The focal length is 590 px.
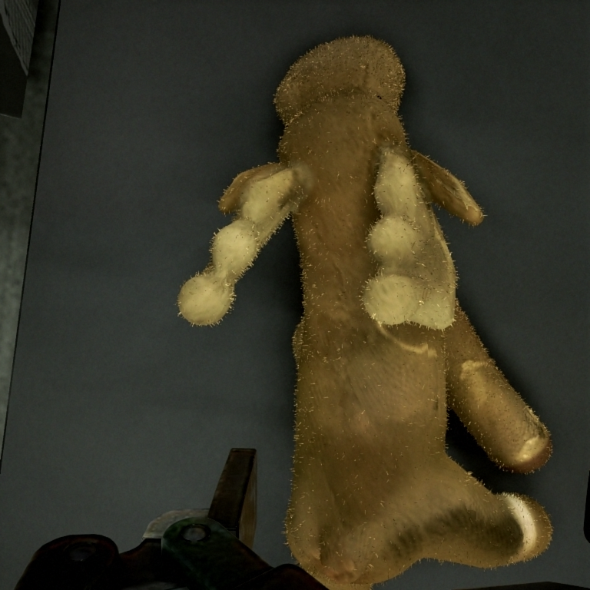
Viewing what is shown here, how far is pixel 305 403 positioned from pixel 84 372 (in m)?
0.11

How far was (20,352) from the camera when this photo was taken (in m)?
0.26

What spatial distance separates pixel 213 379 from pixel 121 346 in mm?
43

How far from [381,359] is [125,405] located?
0.13 m

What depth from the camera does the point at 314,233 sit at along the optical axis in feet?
0.65

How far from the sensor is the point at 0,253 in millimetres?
979

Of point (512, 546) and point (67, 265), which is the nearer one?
point (512, 546)

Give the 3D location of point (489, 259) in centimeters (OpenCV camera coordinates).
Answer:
(8.2, -1.5, 24.6)

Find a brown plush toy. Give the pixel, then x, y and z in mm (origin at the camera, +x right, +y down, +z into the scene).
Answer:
(346,155), at (16, -44, 185)

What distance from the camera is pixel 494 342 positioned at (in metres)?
0.25

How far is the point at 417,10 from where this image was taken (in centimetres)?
23.0

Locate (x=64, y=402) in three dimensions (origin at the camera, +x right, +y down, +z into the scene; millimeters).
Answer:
(-102, 48, 260)

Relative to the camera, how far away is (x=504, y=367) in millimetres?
254

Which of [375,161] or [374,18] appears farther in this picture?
[374,18]

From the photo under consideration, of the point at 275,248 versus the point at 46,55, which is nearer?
the point at 275,248

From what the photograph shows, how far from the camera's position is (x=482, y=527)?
7.20 inches

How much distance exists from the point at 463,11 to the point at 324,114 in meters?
0.09

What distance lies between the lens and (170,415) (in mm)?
260
